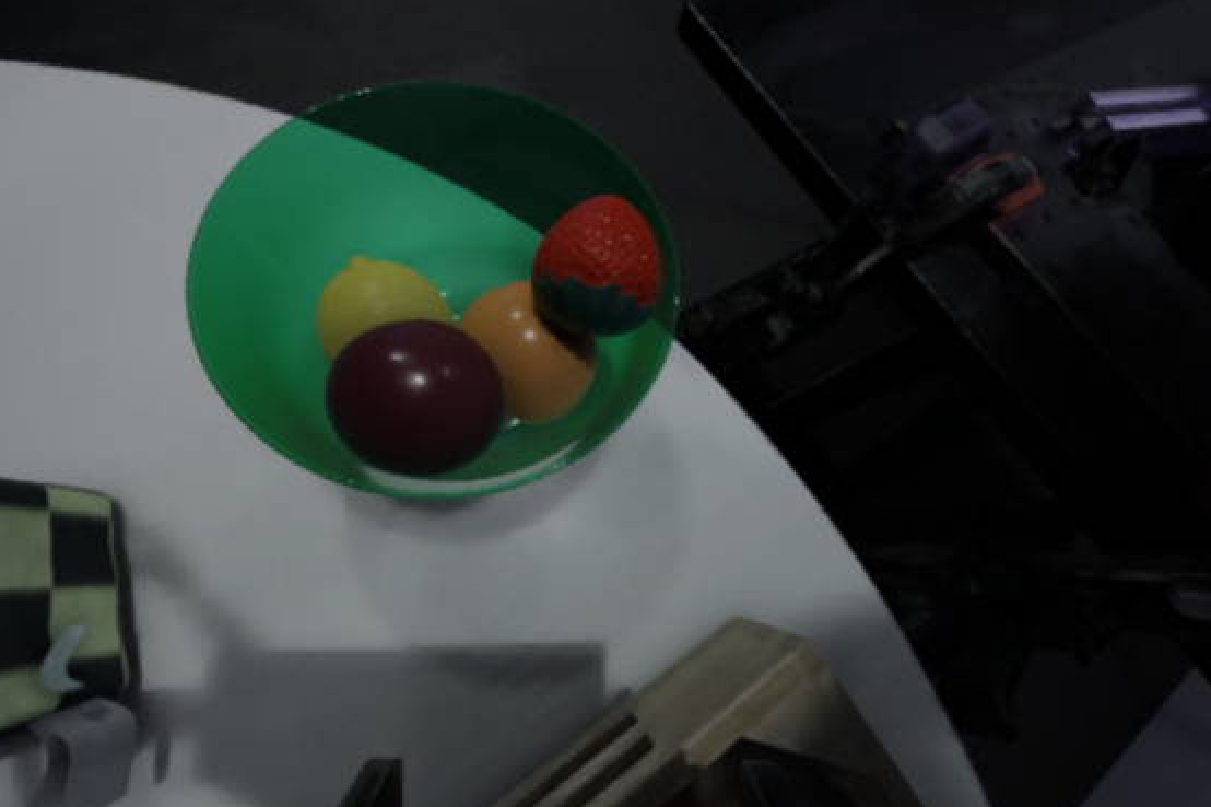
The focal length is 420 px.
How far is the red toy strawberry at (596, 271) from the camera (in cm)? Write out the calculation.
Real size ≈ 4.5 cm
Opposite edges: (596, 196), (596, 336)
Size in pixels = 336 − 196 = 140 px
Depth = focal length × real size ÷ size in pixels = 420 × 4.5 ÷ 140 = 13.5 cm
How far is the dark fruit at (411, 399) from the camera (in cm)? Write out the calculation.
Real size ≈ 5.1 cm
Opposite edges: (328, 414), (504, 384)
Size in pixels = √((504 − 328)² + (414 − 384)²) = 179 px
Depth = focal length × real size ÷ size in pixels = 420 × 5.1 ÷ 179 = 12.0 cm
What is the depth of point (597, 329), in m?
0.143
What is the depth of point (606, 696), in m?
0.177
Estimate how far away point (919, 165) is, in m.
0.181
